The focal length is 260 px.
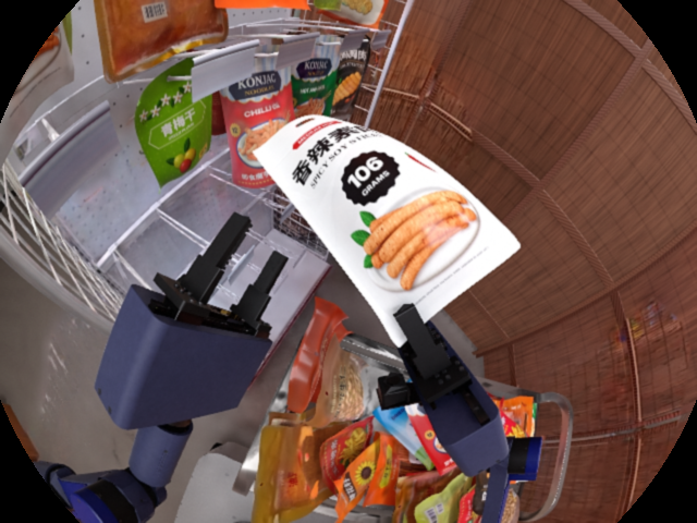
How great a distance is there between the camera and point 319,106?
48.1 cm

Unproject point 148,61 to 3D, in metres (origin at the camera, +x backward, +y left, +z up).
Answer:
(-0.153, 0.209, 0.209)

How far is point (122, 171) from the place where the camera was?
359 mm

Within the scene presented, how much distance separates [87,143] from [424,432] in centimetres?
66.8

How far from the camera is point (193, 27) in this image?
167 mm

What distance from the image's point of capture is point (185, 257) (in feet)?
2.38

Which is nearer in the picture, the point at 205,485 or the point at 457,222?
the point at 457,222

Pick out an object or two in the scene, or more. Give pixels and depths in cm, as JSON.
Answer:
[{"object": "metal trolley", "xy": [566, 439], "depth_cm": 37.7}, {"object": "tan peanut packet", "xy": [334, 365], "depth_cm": 42.0}]

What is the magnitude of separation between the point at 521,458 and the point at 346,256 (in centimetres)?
32.8

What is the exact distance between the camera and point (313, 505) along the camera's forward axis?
11.83 inches

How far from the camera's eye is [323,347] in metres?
0.41

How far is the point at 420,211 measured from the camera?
0.16 metres

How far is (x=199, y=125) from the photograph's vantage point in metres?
0.30

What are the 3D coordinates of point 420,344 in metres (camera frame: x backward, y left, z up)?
(-0.173, -0.052, -0.060)

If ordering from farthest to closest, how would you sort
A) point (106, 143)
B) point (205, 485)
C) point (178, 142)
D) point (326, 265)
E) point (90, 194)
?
point (326, 265)
point (205, 485)
point (90, 194)
point (178, 142)
point (106, 143)

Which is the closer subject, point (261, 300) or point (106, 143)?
point (106, 143)

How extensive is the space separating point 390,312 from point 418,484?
18.88 inches

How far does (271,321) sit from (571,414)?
3.644 ft
